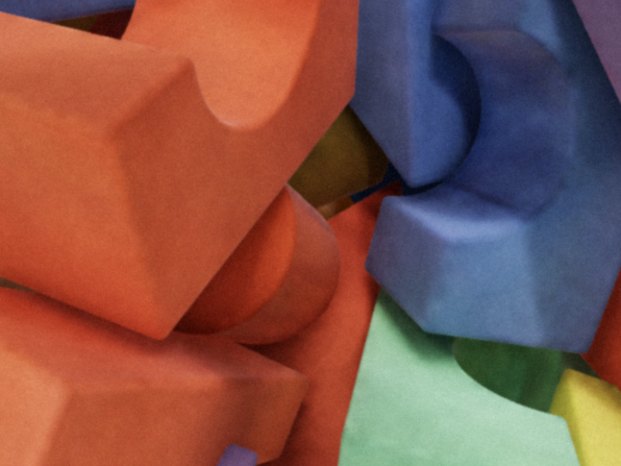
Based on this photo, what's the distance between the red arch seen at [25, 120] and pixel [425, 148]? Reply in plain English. distance from the red arch seen at [25, 120] to pixel [425, 148] is roughly 3.6 in
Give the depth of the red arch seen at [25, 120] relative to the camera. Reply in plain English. Measured from the camera, the red arch seen at [25, 120] is 2.9 in away.
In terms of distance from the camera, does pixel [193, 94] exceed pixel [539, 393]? nope
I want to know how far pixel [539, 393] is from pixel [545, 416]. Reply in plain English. The real-world distance between pixel [539, 393] and pixel [545, 416] is approximately 1.6 in.
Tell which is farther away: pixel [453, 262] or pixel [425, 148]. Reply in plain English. Of the pair pixel [453, 262] and pixel [425, 148], the one farther out is pixel [425, 148].
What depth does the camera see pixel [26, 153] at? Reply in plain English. The camera is separated from pixel [26, 153] by 3.1 in.
